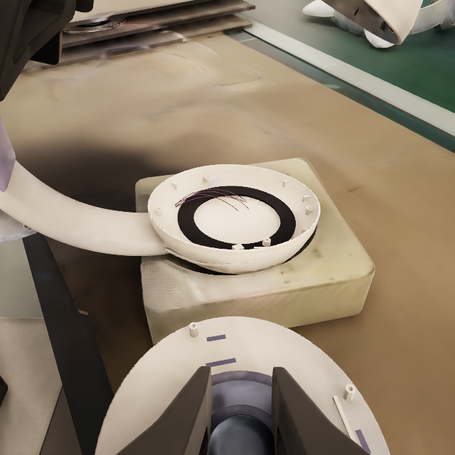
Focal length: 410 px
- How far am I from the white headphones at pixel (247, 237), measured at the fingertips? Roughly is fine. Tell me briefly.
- Around 11 cm to the white headphones at pixel (247, 237).
